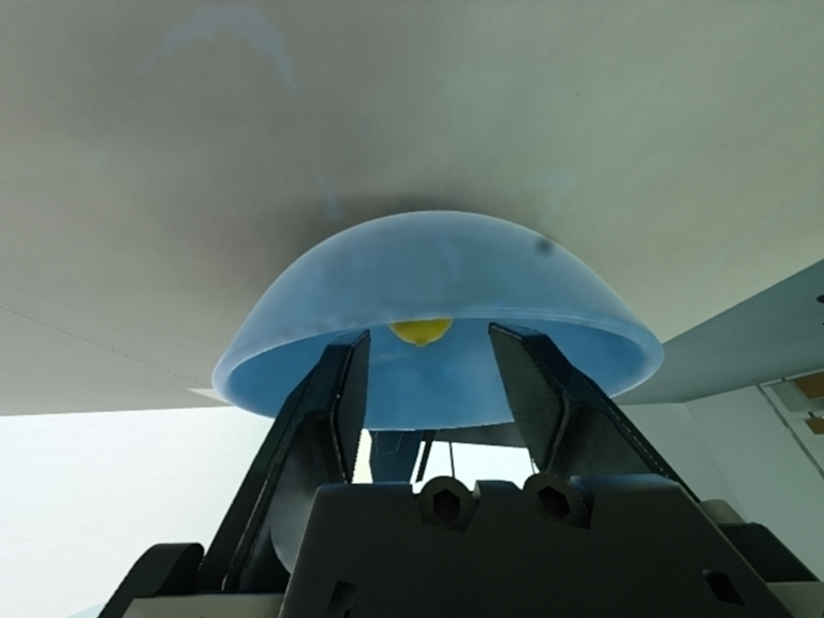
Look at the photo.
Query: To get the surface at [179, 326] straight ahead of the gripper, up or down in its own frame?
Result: down
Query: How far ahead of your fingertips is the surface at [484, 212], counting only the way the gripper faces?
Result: 0.8 centimetres
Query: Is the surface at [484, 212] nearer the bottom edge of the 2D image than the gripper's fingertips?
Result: no
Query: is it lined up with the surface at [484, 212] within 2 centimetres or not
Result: no
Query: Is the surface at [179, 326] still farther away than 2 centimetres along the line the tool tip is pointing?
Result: yes
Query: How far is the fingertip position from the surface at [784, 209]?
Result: 13.9 centimetres
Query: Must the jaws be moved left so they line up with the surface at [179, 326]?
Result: yes
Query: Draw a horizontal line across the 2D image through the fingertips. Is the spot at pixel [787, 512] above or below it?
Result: below
